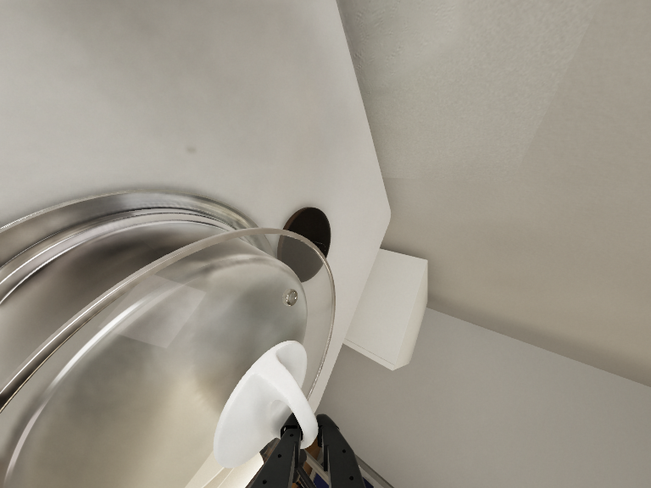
Straight-line distance, the surface at (95, 175) to the surface at (603, 152): 58.1 centimetres.
Between the surface at (479, 137) and the surface at (370, 166), the one that lies farther from the camera is the surface at (370, 166).
Comparing the surface at (470, 318) with the surface at (482, 8), the object at greater depth is the surface at (470, 318).
The surface at (95, 175) sits 13.0 centimetres from the camera.
Along the optical axis, the surface at (603, 152) is offset behind the surface at (503, 62) by 4.0 centimetres.
The actual distance between the surface at (370, 166) and the surface at (503, 62) is close to 24.3 centimetres.
